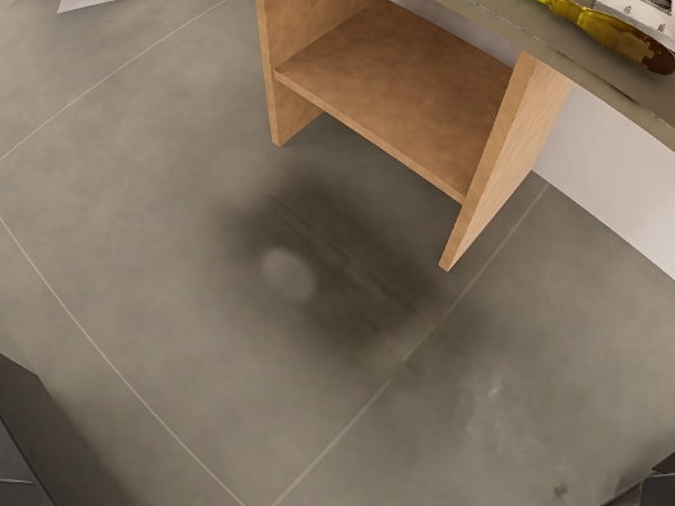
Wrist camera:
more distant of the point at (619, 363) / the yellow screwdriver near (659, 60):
the point at (619, 363)
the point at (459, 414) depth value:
682 mm
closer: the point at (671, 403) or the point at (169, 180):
the point at (671, 403)
